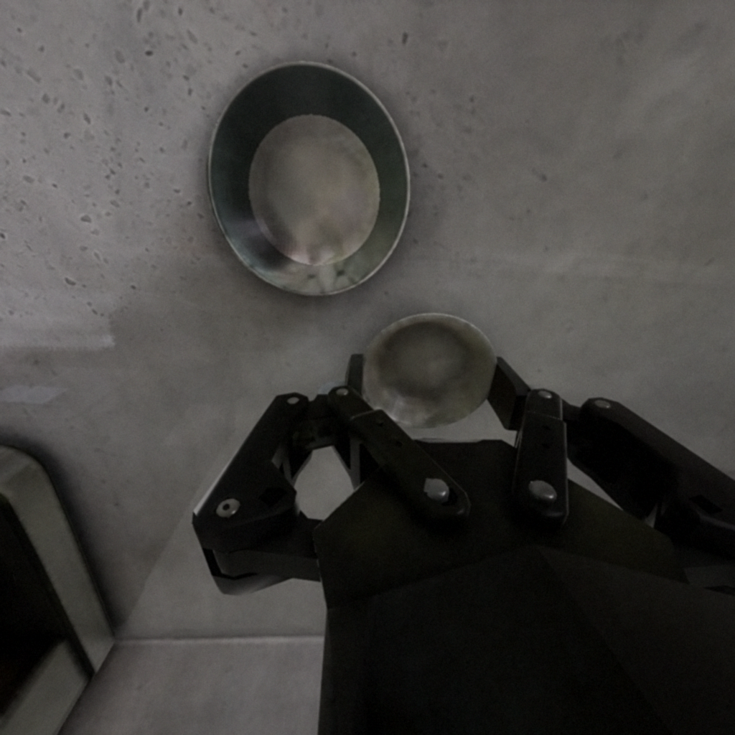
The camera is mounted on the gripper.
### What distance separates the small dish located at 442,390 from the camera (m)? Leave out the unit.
0.179

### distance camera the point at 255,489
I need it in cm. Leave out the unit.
7.7

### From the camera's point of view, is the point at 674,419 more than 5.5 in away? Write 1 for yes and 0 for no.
1

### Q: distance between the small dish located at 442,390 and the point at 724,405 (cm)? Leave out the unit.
23.1

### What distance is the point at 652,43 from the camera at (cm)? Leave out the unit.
14.0

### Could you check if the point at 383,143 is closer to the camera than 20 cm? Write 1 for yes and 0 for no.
1

